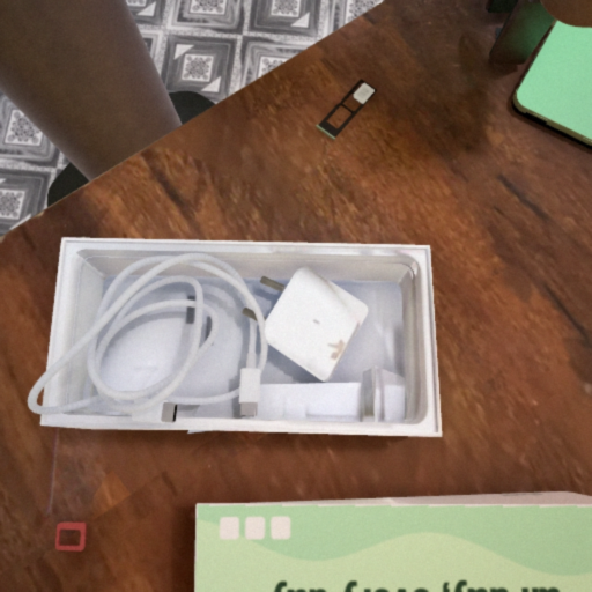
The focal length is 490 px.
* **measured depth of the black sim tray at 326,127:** 31 cm.
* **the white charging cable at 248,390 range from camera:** 24 cm.
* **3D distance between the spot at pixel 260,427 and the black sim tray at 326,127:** 19 cm.
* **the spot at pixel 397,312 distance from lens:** 27 cm.
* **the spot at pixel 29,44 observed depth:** 45 cm.
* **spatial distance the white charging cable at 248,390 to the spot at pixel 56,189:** 98 cm.
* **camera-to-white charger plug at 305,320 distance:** 25 cm.
